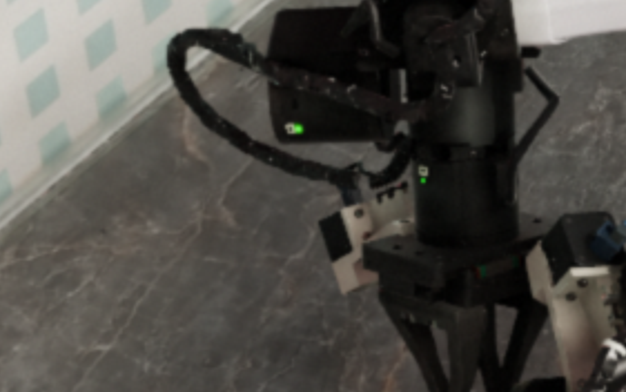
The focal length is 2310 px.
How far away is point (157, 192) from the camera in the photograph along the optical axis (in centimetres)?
156.8

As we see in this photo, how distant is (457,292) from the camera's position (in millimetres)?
1206

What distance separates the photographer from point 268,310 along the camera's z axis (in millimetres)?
1482

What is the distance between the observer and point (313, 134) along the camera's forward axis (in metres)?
1.224

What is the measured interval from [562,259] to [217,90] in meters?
0.526

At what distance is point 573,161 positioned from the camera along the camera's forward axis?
1566mm

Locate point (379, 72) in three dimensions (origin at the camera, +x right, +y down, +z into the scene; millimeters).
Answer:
(35, -65, 1208)

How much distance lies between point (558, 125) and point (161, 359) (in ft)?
1.095

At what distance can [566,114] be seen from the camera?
1.601 metres

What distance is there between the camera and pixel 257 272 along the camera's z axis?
59.34 inches

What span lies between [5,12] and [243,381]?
30.2cm

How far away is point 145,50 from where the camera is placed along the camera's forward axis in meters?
1.674

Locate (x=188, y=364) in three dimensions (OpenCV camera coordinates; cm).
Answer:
(-7.9, 10.6, 145.3)

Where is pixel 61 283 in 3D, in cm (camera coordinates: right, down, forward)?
(-16.5, 5.8, 151.0)

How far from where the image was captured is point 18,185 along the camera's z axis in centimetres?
161.6
